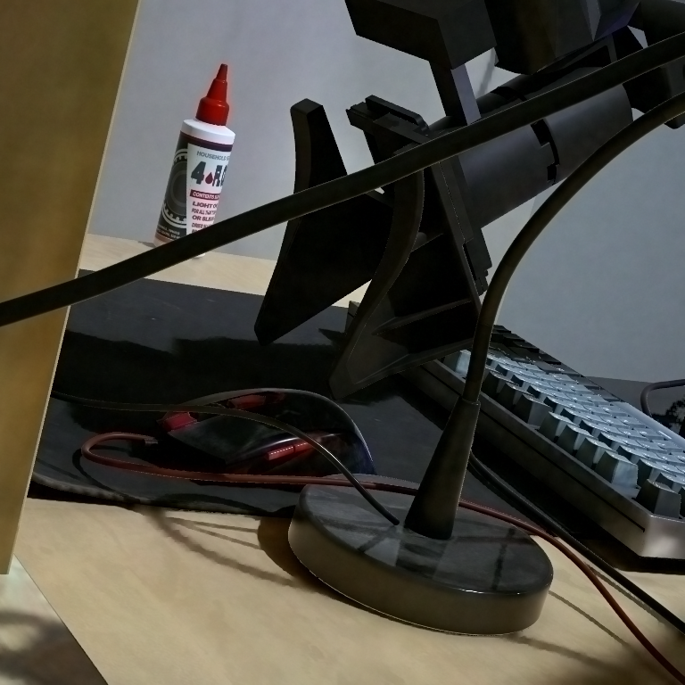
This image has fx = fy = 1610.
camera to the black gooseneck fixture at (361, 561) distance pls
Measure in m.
0.673 metres.

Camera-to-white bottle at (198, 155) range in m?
1.218 metres.

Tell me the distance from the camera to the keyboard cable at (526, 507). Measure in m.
0.845 metres.

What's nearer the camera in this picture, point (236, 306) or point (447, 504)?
Point (447, 504).

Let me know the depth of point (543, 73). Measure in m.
0.785 metres.

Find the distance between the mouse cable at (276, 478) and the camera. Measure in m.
0.709 metres.

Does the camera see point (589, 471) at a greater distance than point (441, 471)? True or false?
True.

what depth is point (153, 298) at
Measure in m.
1.078 metres.

